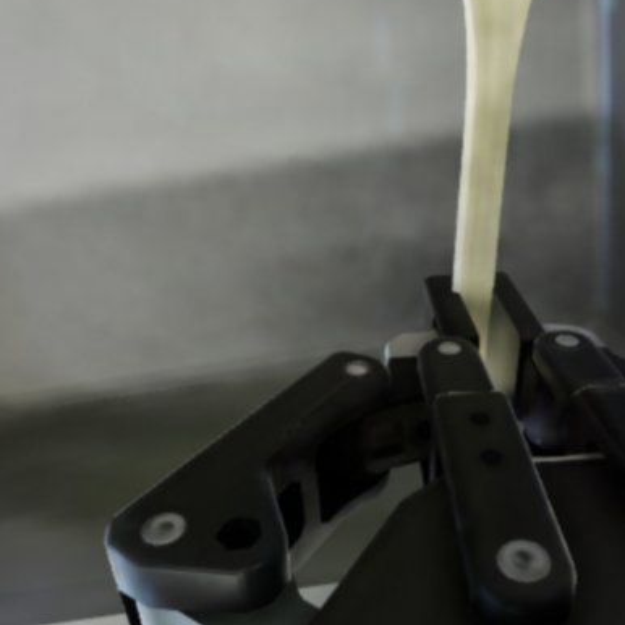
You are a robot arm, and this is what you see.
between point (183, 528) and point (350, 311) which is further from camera Point (350, 311).
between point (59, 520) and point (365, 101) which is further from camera Point (365, 101).
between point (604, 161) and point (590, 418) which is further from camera Point (604, 161).
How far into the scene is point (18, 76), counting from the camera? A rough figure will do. ~11 inches.
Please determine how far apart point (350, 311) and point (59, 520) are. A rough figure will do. ~6 inches.
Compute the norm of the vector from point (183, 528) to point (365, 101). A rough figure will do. ~9 inches.
